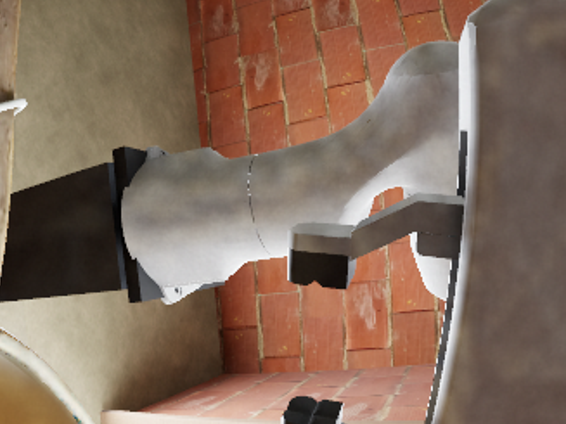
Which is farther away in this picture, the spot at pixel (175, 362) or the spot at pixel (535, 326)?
the spot at pixel (175, 362)
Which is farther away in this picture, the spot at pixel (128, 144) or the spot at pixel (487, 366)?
the spot at pixel (128, 144)
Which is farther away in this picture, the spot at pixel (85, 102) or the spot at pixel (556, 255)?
the spot at pixel (85, 102)
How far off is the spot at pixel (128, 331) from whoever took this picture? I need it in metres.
about 1.63 m
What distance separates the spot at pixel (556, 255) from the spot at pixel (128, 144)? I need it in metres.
about 1.88 m
